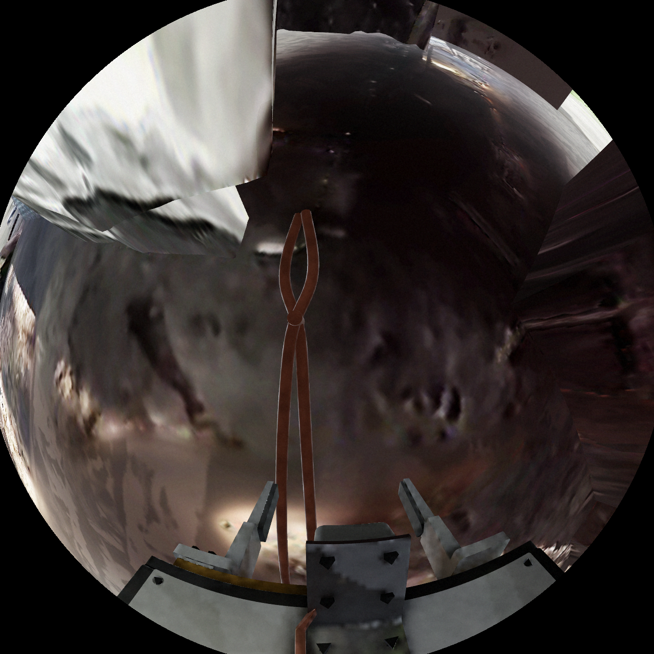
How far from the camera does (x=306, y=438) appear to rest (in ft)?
0.653

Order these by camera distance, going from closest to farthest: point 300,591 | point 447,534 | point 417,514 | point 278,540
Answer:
point 300,591
point 447,534
point 417,514
point 278,540

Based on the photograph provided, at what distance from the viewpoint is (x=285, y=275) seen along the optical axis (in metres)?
0.225

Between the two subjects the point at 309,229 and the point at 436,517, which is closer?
the point at 436,517

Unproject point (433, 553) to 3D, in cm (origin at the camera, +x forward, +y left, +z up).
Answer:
(6.8, -5.2, -11.1)

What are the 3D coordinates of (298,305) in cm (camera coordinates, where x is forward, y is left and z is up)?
(21.4, 2.6, 2.0)

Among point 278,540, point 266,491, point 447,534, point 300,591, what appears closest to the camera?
point 300,591

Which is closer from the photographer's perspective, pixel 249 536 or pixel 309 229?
pixel 249 536

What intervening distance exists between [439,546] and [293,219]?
29.1cm

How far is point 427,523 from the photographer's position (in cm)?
8.4

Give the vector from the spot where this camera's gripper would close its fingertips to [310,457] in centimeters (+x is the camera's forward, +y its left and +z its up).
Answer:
(6.6, 2.3, -1.1)

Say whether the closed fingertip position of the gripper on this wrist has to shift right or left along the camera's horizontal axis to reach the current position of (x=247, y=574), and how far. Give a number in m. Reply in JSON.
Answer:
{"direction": "left", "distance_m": 0.044}

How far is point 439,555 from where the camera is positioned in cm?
6.3

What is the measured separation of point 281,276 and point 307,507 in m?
0.234

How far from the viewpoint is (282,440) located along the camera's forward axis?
0.193m

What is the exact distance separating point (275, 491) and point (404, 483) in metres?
0.085

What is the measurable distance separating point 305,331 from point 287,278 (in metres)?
0.056

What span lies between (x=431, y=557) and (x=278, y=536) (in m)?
0.182

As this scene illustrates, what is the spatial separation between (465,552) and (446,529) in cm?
2.5

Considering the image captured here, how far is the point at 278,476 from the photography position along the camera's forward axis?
0.614 feet

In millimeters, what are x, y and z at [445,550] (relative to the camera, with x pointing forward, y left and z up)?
(61, -52, -99)

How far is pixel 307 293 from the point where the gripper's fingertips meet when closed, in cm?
16.7

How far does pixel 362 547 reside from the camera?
0.132 ft

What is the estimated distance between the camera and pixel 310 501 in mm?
187

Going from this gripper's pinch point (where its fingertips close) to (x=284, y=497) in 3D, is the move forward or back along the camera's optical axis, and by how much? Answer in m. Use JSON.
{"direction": "forward", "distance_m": 0.053}

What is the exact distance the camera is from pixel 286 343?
8.19 inches

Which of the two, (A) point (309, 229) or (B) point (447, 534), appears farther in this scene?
(A) point (309, 229)
